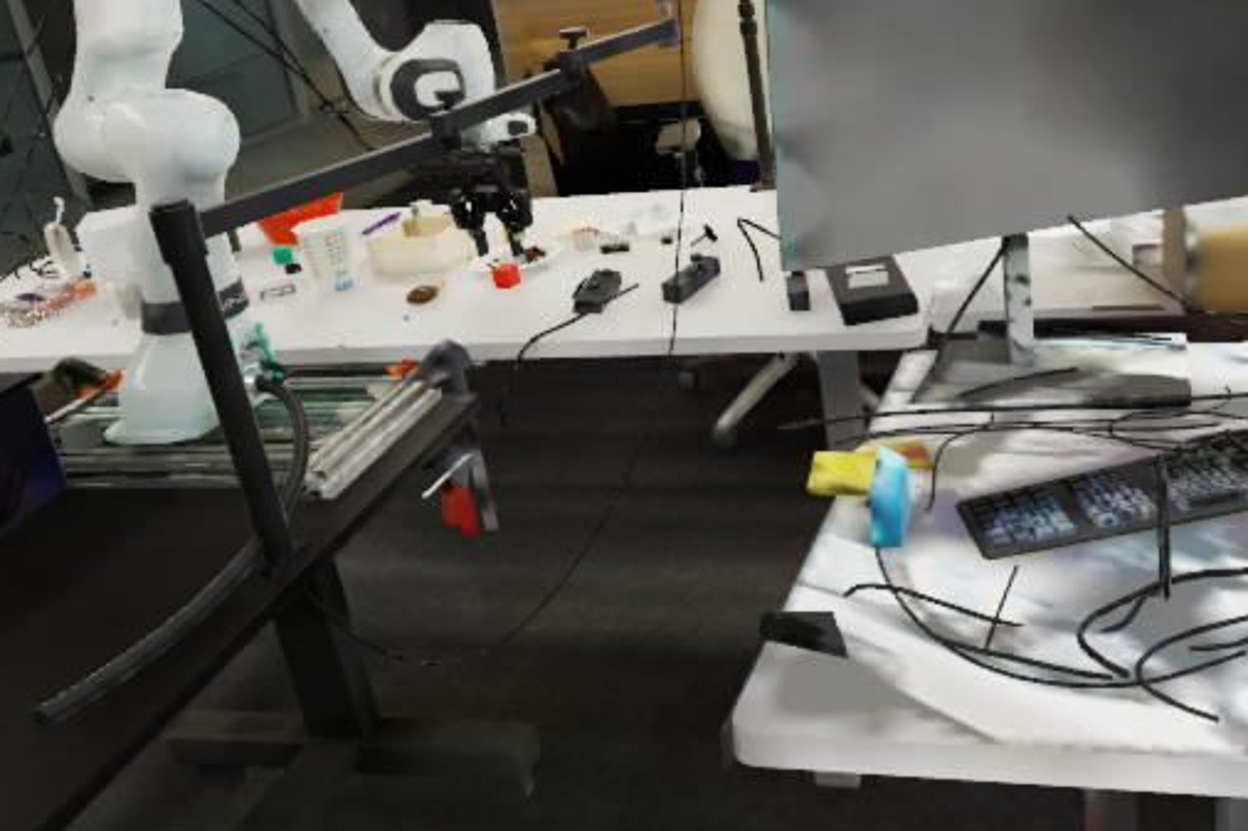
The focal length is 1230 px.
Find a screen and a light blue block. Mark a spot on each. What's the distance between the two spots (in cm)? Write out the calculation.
Screen: at (960, 122), depth ~ 119.6 cm
Light blue block: at (886, 491), depth ~ 105.5 cm
Difference across the image ~ 35.3 cm
Depth difference = 119.6 - 105.5 = 14.1 cm
Distance = sqrt(difference across the image**2 + depth difference**2) = sqrt(35.3**2 + 14.1**2) = 38.0 cm
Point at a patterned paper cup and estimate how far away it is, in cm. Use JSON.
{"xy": [316, 235], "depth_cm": 192.3}
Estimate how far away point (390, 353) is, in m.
1.728
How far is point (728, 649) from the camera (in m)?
2.277
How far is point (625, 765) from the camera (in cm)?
201.6
